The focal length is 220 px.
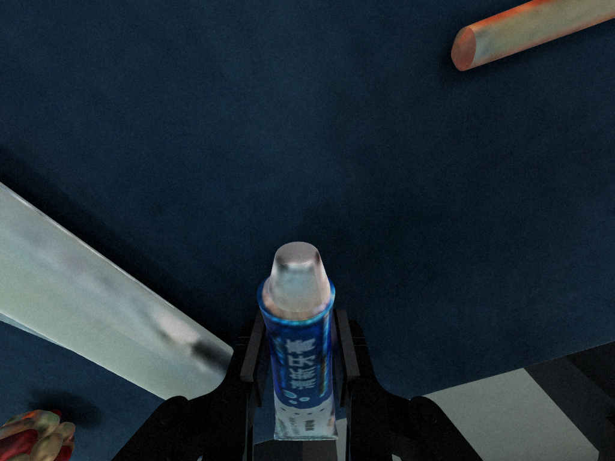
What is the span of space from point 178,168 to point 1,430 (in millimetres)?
260

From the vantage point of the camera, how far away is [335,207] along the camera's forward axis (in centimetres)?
12.4

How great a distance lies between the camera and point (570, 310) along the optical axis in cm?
16.0

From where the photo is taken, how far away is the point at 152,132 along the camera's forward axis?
107 mm

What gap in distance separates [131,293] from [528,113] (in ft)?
0.735

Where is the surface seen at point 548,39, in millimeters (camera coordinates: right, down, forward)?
(92, -73, 84)

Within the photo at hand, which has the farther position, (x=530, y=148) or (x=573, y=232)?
(x=573, y=232)

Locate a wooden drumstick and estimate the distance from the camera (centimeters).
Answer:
(486, 38), 8.1 centimeters

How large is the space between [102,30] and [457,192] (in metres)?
0.180

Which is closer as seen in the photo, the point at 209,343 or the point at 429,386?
the point at 209,343

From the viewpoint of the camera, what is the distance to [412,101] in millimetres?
102

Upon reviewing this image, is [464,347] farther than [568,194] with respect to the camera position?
Yes

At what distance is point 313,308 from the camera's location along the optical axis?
0.297 ft

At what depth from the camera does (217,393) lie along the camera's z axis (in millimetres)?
79

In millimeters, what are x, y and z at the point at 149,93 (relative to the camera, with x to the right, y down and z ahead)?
(-71, -62, 100)

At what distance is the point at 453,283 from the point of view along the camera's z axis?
0.487ft

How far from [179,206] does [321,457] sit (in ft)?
1.466

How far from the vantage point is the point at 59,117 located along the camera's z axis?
0.104m
